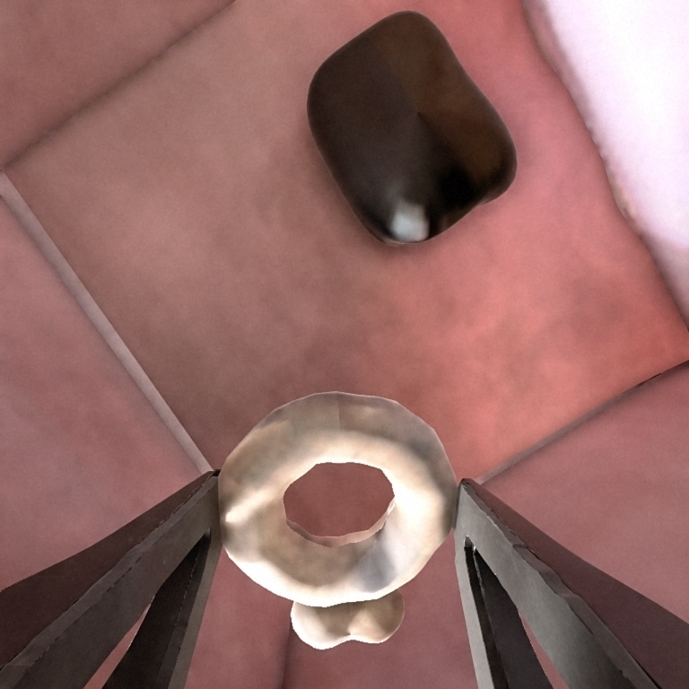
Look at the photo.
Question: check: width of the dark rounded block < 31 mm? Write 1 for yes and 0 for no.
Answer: 0

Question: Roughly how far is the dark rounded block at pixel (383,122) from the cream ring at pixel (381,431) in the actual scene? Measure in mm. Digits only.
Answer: 134

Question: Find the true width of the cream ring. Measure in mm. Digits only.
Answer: 59

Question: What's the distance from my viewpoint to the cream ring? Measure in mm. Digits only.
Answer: 80

